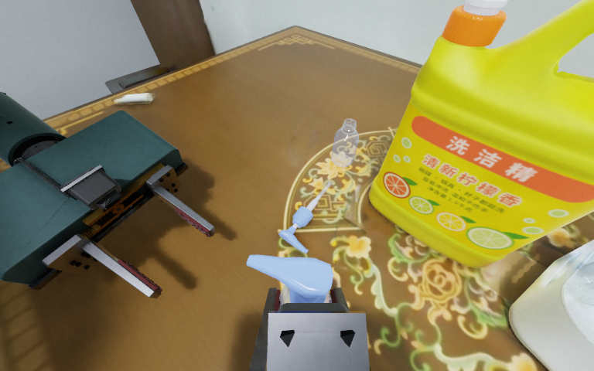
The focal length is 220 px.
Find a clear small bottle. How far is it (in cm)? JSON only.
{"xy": [344, 159], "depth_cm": 32.7}
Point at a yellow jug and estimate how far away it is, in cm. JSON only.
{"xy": [471, 144], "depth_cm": 16.3}
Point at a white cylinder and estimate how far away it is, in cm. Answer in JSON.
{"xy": [137, 98], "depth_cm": 44.7}
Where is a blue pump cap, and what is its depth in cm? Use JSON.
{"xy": [301, 272], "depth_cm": 9.7}
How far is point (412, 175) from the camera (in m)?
0.215
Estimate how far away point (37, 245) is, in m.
0.159
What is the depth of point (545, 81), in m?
0.131
